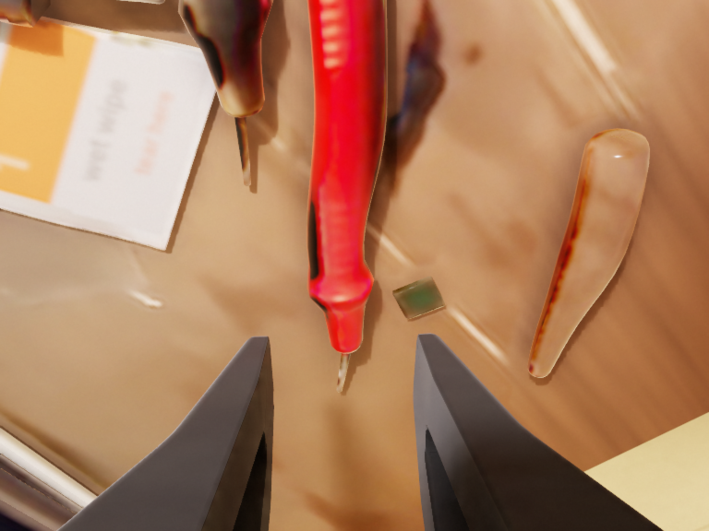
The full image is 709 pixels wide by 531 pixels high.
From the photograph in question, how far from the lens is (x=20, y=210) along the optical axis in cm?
13.8

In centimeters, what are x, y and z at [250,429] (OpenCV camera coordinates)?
(-1.3, 2.0, 9.0)

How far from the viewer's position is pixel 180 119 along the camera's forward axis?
0.13 m

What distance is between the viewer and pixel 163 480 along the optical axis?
71 mm

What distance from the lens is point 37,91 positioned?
12.5 cm

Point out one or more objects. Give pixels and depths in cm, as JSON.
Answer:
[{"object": "red multimeter probe", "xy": [356, 103], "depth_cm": 11.7}, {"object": "small dark chip", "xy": [415, 301], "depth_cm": 15.4}]

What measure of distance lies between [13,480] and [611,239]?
0.14 m

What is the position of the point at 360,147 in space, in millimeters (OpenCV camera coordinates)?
(1, -20, 122)

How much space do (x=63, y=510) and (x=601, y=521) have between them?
14.6cm

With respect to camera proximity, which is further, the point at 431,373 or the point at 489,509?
the point at 431,373

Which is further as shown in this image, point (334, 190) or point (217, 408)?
point (334, 190)

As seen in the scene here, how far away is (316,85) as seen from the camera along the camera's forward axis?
0.389 ft

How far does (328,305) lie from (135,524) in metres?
0.08

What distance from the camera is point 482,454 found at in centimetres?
7.6

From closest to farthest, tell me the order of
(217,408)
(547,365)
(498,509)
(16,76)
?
(498,509) → (217,408) → (16,76) → (547,365)

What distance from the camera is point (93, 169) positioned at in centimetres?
13.4

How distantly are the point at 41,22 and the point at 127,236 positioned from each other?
0.04 meters

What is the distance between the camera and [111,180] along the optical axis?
135 millimetres
